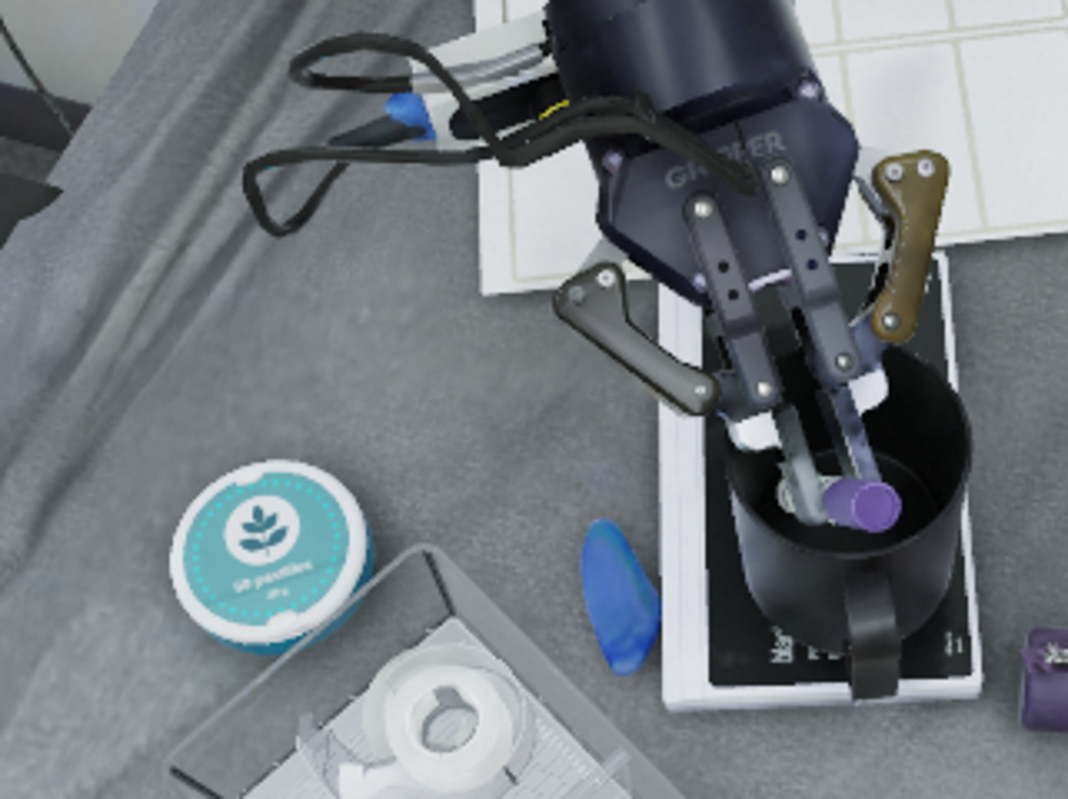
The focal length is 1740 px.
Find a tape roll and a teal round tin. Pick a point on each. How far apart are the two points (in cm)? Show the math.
Tape roll: pixel (514, 717), depth ≈ 65.0 cm
Teal round tin: pixel (267, 531), depth ≈ 69.0 cm
Difference across the image ≈ 12.5 cm
Depth difference = 69.0 - 65.0 = 4.0 cm
Distance = √(difference across the image² + depth difference²) = √(12.5² + 4.0²) = 13.1 cm
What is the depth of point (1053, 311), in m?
0.726
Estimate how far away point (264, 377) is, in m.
0.741
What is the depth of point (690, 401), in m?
0.528
